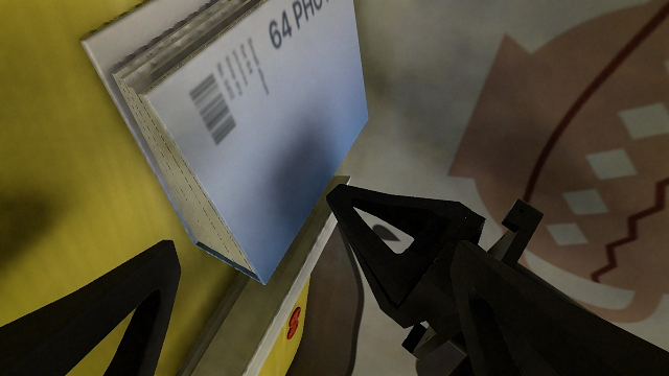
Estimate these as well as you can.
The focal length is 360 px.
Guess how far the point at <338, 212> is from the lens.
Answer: 0.217 m
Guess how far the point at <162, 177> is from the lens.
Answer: 0.157 m
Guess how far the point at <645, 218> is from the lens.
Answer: 0.247 m
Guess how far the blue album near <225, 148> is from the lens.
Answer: 0.149 m
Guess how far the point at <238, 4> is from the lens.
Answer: 0.153 m
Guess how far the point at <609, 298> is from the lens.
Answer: 0.289 m
